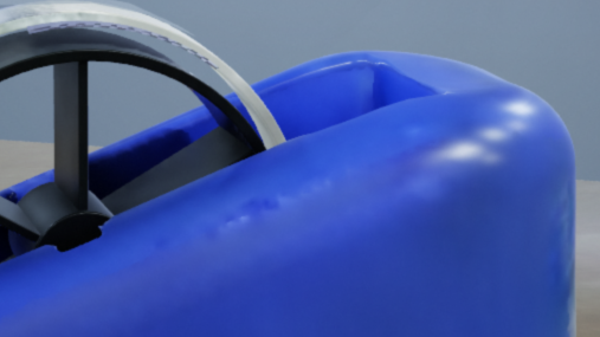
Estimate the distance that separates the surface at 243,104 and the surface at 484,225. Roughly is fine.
6 cm
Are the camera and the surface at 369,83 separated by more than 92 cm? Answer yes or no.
no
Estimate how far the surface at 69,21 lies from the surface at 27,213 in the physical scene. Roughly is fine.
3 cm
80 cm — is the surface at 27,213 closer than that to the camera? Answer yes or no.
yes
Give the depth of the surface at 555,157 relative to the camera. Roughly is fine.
34 cm
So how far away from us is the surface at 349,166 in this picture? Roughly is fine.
33 cm
